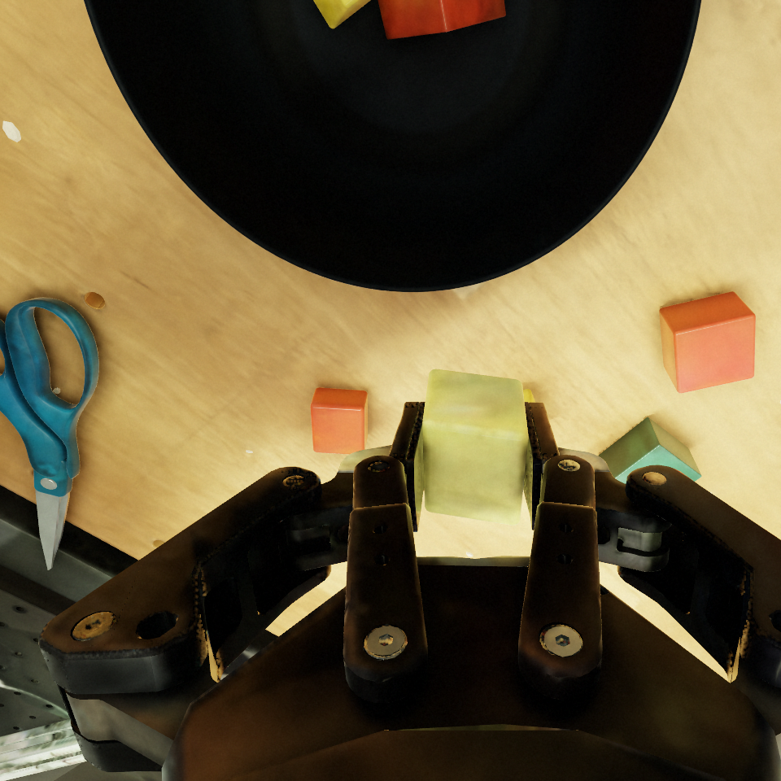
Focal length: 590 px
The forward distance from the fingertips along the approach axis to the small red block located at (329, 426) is 11.4 centimeters.
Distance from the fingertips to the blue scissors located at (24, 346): 24.4 centimeters.
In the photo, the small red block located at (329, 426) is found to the left of the gripper.
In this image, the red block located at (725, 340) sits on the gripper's right.
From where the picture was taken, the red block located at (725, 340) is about 27.5 centimeters away.
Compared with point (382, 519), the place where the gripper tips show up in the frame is higher.
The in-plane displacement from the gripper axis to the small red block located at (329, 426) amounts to 7.7 centimeters to the left and 5.5 centimeters down.
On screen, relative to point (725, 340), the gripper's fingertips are lower.
